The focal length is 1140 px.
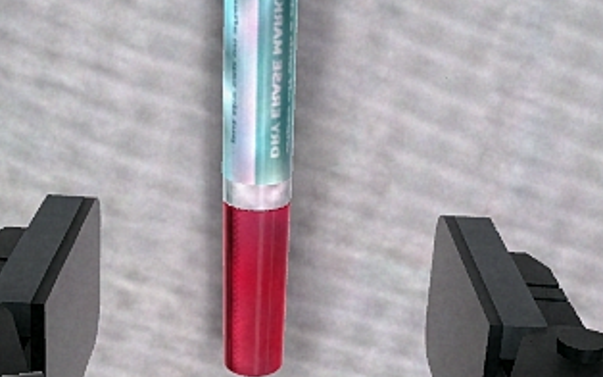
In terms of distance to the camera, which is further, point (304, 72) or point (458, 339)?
point (304, 72)

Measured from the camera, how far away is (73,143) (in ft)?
0.874

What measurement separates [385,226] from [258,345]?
42 mm

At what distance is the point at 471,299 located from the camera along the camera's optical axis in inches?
5.28

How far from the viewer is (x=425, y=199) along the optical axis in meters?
0.274

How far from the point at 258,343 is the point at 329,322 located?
24mm

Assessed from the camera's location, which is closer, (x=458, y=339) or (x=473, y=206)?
(x=458, y=339)

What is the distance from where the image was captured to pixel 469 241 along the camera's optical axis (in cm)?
14.7

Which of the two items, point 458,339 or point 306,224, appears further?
point 306,224

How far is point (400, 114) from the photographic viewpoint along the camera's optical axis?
266mm

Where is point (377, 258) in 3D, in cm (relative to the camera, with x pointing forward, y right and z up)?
(27.8, 1.9, -1.7)

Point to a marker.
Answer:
(250, 133)

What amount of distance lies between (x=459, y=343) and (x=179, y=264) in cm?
14.6

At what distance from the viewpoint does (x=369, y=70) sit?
262 millimetres

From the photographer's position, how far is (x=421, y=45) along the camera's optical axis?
26.1 cm

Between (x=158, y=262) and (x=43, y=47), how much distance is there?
59 millimetres

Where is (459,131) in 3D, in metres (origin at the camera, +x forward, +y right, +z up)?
(0.268, 0.037, 0.013)

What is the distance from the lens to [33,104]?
0.263 metres
